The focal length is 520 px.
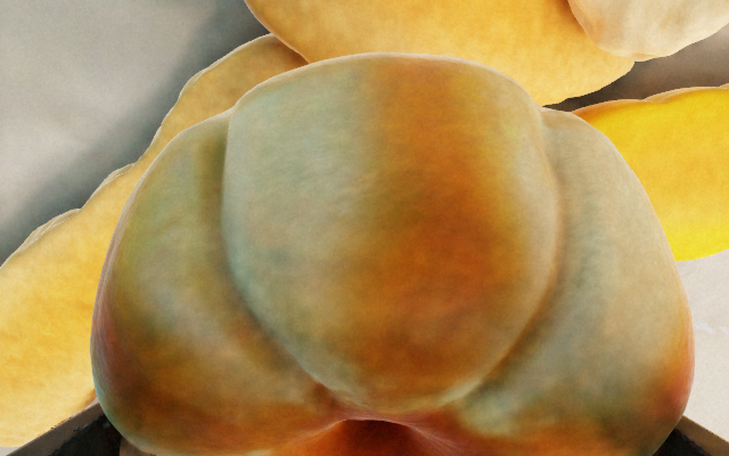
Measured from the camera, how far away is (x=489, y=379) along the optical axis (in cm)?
6.1

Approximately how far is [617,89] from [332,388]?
0.597 ft

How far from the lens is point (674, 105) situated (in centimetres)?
16.4

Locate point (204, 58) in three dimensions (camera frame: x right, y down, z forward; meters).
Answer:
(-0.058, -0.062, 0.188)

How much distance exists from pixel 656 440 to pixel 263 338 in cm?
5.1

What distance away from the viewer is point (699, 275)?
0.23 metres

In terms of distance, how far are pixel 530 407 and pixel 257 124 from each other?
4.6cm

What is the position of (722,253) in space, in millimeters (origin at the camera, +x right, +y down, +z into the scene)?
(154, 11, 222)

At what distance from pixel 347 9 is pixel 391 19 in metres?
0.01

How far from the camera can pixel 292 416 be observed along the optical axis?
64mm

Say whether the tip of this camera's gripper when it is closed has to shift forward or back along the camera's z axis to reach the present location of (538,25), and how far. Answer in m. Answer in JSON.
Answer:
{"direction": "forward", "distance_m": 0.060}

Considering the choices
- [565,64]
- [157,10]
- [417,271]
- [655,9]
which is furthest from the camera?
[157,10]

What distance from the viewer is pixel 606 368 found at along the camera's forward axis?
5.7cm

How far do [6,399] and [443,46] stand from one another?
0.683 ft

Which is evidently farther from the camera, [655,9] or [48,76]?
[48,76]

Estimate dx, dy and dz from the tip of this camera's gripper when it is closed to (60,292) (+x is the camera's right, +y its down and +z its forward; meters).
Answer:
(-0.111, -0.009, 0.093)

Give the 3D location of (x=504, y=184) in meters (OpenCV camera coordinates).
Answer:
(0.015, -0.005, 0.055)

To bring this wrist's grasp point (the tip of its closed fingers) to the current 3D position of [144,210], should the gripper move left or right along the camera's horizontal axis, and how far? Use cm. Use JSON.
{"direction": "left", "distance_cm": 3.0}

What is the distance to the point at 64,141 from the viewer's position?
7.85 inches

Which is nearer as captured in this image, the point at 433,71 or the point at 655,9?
the point at 433,71

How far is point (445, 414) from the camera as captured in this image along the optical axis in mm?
64

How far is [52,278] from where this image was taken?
7.19 inches

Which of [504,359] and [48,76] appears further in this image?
[48,76]

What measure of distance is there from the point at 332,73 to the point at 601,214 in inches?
1.46

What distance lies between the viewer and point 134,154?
0.20 meters

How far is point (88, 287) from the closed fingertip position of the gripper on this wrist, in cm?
13.6

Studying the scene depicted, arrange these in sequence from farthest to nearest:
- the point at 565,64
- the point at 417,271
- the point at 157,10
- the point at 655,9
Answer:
the point at 157,10 > the point at 565,64 > the point at 655,9 > the point at 417,271
